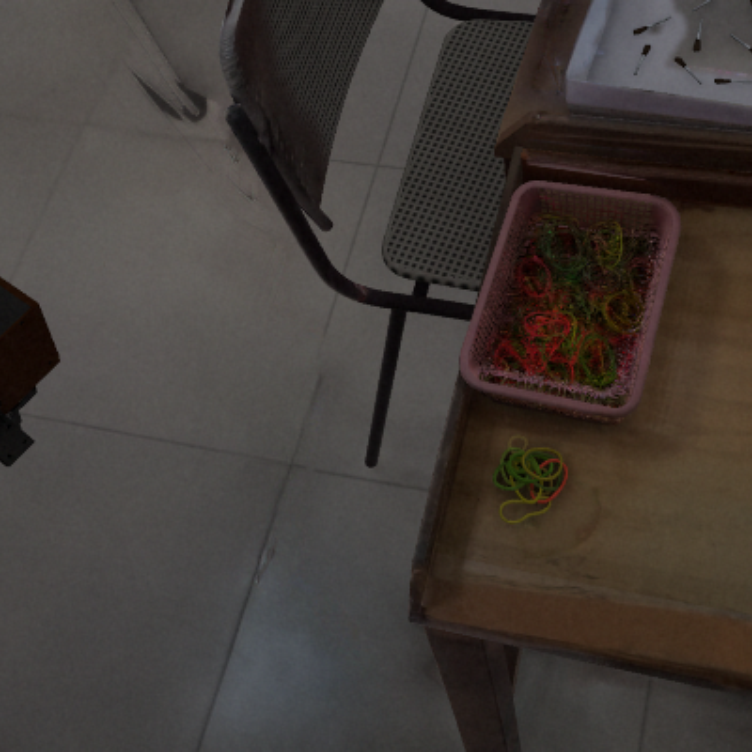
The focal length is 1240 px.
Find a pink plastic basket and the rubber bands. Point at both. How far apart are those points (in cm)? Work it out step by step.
Pink plastic basket: at (670, 226), depth: about 113.7 cm
Rubber bands: at (563, 341), depth: about 112.4 cm
Offset across the image: about 14.6 cm
Depth offset = 113.7 - 112.4 = 1.3 cm
Total distance = sqrt(offset across the image^2 + depth offset^2) = sqrt(14.6^2 + 1.3^2) = 14.7 cm
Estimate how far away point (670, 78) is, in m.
1.273
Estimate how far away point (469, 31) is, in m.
1.670
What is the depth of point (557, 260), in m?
1.161
